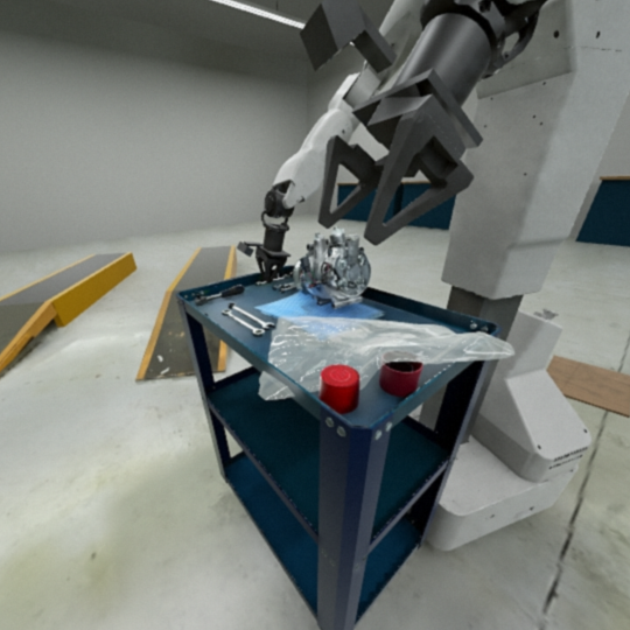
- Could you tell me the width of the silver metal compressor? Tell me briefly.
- Measured across, the silver metal compressor comes to 169 mm.
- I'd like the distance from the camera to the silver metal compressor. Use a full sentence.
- The picture puts the silver metal compressor at a depth of 587 mm.
